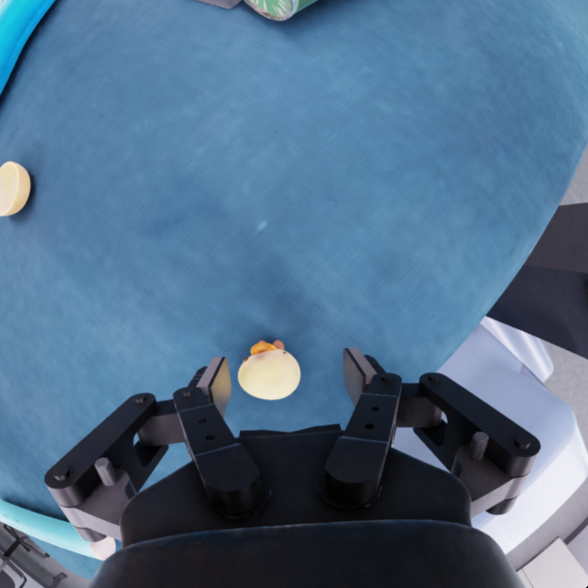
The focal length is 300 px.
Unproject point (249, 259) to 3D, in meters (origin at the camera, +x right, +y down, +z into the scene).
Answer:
(-0.027, -0.021, 0.180)

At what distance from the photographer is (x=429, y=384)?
0.326 ft

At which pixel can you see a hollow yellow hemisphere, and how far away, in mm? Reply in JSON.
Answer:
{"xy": [4, 182], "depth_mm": 158}

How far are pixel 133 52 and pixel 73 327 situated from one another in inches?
9.02

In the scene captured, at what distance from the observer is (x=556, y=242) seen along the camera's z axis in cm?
25.6

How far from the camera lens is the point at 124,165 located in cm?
16.9

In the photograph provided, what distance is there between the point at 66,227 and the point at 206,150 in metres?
0.127

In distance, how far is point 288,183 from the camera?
0.567ft

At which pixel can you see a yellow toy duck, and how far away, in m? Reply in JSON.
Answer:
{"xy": [266, 366], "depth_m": 0.155}

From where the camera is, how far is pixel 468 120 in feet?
0.537

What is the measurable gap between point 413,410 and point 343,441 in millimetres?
52

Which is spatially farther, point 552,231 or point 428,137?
point 552,231

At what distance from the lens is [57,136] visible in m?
0.163

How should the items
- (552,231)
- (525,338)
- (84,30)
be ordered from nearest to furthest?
(84,30)
(552,231)
(525,338)

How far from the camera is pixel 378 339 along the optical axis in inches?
7.39

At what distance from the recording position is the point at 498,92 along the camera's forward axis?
0.158 meters

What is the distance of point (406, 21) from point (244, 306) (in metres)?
0.256

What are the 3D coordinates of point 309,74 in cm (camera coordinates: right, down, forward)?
(1.3, -14.8, 16.0)

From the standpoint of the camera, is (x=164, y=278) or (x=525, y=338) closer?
(x=164, y=278)
